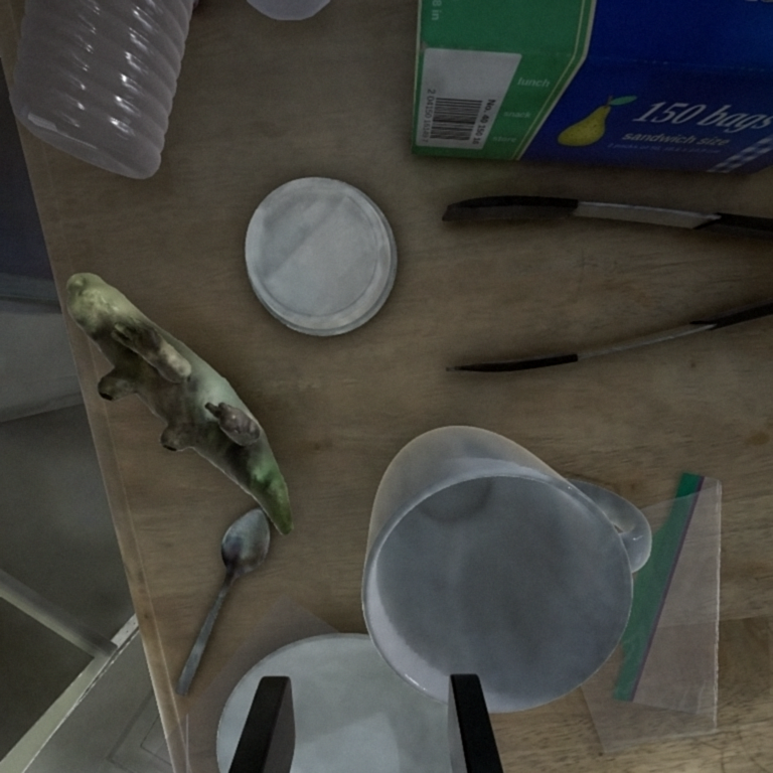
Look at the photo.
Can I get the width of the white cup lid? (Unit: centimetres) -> 8.2
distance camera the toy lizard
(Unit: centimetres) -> 17.3
